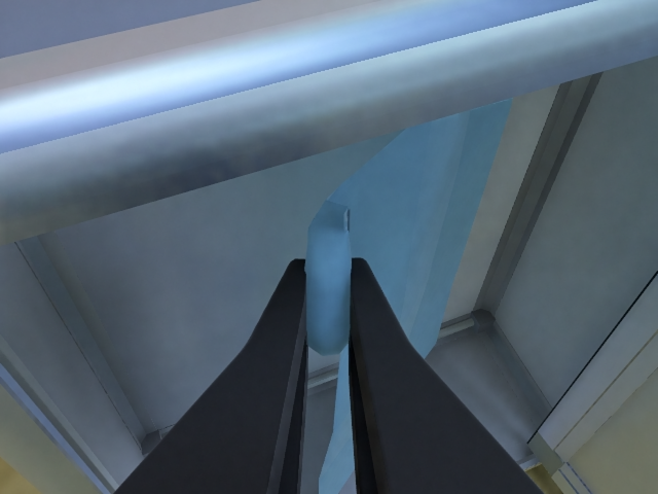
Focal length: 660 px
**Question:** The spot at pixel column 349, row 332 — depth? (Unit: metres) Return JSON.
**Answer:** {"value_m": 0.131}

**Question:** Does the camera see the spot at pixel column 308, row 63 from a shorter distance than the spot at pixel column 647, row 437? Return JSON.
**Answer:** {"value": true}

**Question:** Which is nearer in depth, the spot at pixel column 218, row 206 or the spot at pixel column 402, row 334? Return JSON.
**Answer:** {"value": "spot at pixel column 402, row 334"}

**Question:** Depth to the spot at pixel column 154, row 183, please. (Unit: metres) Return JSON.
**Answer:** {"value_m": 0.072}

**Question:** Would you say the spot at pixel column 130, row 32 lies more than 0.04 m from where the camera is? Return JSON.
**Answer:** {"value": true}

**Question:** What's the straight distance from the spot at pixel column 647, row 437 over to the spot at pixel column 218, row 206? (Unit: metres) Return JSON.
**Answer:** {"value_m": 0.169}

